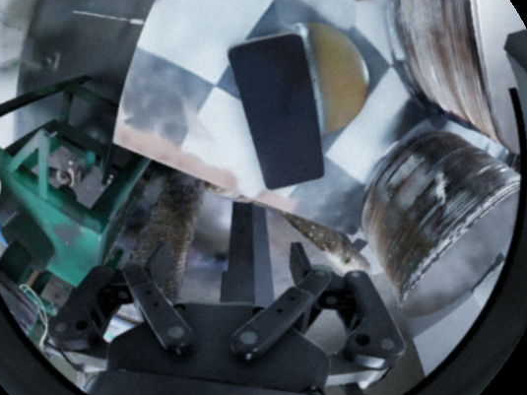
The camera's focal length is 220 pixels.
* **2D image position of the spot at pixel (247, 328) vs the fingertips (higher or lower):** Lower
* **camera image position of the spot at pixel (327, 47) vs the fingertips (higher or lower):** Higher
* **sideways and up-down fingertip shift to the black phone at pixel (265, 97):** Right: 3 centimeters, then up: 12 centimeters
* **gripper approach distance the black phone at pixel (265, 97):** 6 centimeters
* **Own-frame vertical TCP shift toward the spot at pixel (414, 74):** Up
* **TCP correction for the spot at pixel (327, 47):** Right: 9 centimeters, then up: 18 centimeters
